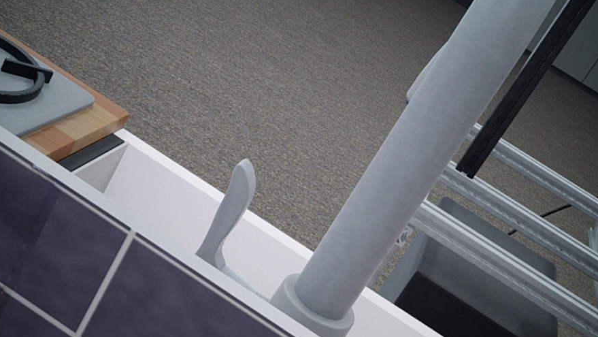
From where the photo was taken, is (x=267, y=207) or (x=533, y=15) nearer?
(x=533, y=15)

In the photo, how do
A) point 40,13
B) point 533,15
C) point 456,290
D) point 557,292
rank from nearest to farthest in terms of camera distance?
point 533,15, point 557,292, point 456,290, point 40,13

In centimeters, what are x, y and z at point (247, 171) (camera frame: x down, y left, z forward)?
(0.1, 2.1, 36.6)

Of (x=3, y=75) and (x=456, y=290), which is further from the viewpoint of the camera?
(x=456, y=290)

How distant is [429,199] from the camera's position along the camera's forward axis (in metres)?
2.405

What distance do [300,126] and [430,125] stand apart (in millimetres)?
2040

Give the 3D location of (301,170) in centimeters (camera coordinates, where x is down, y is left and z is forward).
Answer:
(0.5, -0.6, 212.3)

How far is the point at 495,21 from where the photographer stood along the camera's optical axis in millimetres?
318

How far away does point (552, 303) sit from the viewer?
749mm

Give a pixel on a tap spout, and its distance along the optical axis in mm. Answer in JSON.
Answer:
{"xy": [483, 45], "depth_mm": 319}

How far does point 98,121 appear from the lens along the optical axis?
0.582m

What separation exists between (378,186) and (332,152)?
198.4 cm

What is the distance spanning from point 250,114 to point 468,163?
141.8 cm

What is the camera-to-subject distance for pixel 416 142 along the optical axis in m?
0.335

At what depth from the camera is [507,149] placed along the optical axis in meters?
1.064

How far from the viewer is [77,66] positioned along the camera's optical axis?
1977 mm

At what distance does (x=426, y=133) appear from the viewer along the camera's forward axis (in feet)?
1.092

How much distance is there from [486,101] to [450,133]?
18 millimetres
